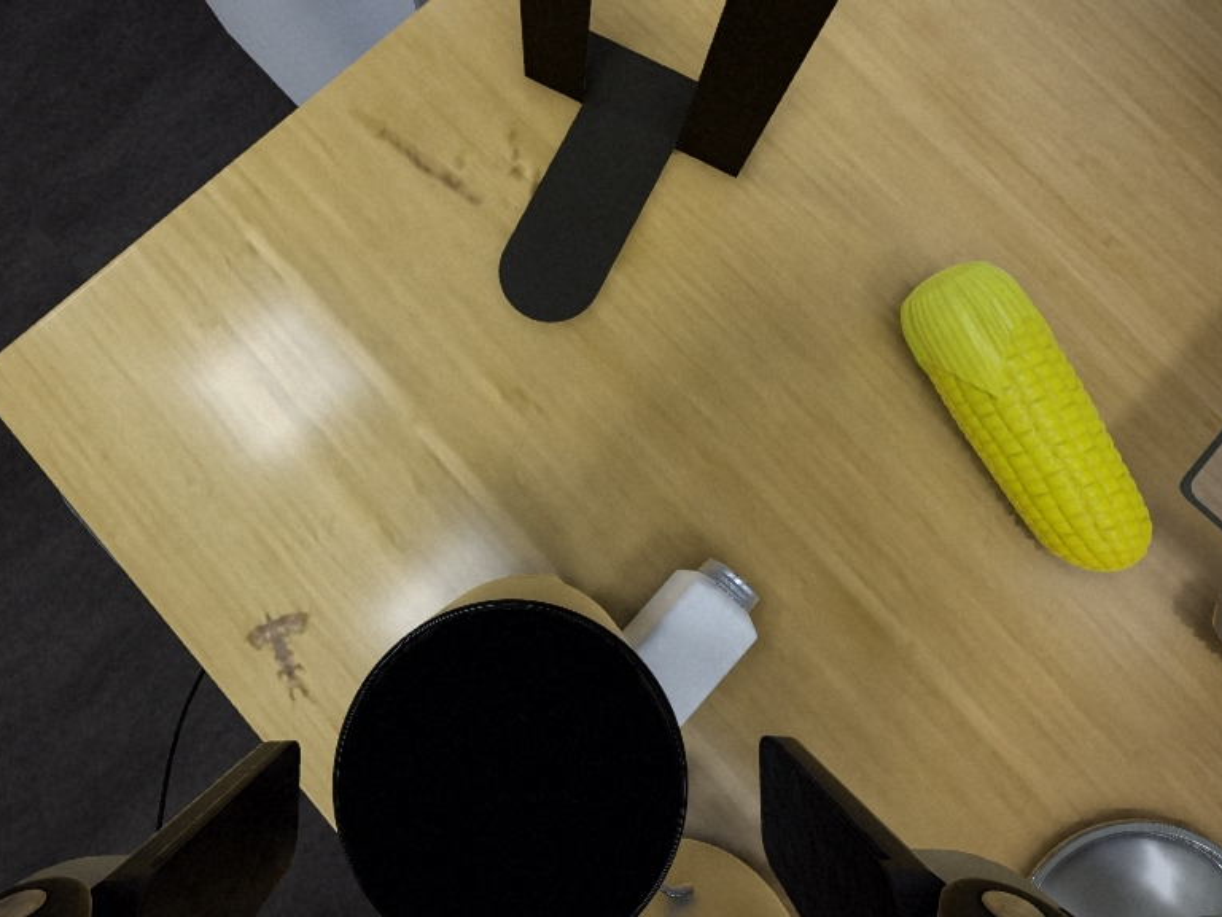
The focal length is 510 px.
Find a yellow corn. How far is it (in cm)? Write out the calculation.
Position in the image: (1046, 449)
Opposite edges: (937, 272), (1126, 568)
Size in the image = √((1126 - 937)² + (568 - 272)²) = 351 px
Actual size ≈ 14.2 cm
Depth = focal length · actual size / size in the image = 510 · 14.2 / 351 = 20.6 cm
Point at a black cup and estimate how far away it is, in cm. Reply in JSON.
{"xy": [500, 688], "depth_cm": 21.8}
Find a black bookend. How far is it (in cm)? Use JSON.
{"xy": [723, 115], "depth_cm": 22.2}
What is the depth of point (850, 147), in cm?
25.5
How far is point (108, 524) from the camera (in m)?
0.24
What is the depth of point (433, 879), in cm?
12.0
